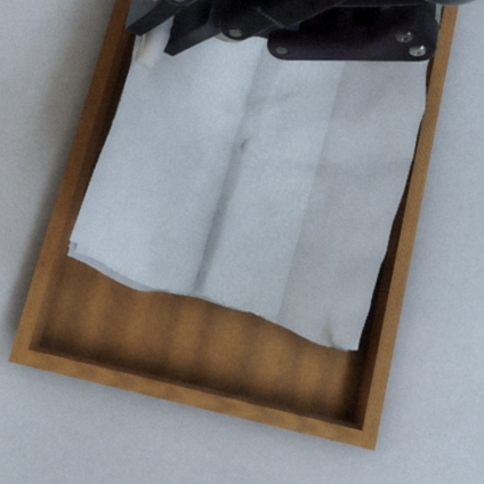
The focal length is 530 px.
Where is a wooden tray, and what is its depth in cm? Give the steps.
Position in the image: (82, 372)
Edges: (24, 354), (360, 436)
Size in the image = sqrt((360 - 24)^2 + (436 - 354)^2) = 346 px
True size ≈ 17.5 cm
Distance from the camera = focal length * true size / size in the image = 530 * 17.5 / 346 = 26.8 cm
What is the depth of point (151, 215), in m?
0.239
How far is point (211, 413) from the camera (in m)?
0.288
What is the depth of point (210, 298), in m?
0.280
